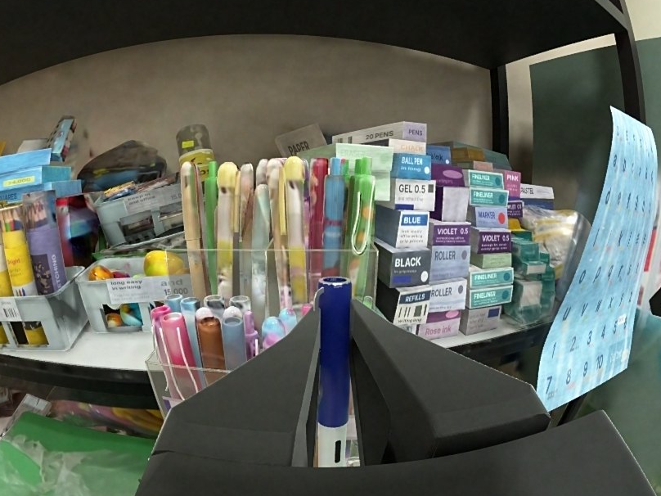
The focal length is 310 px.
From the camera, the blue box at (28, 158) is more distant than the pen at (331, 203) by 10.2 cm.
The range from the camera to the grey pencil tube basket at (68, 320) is 27.8 cm.
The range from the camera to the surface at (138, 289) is 32.2 cm.
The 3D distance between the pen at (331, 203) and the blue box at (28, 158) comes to 47.8 cm.
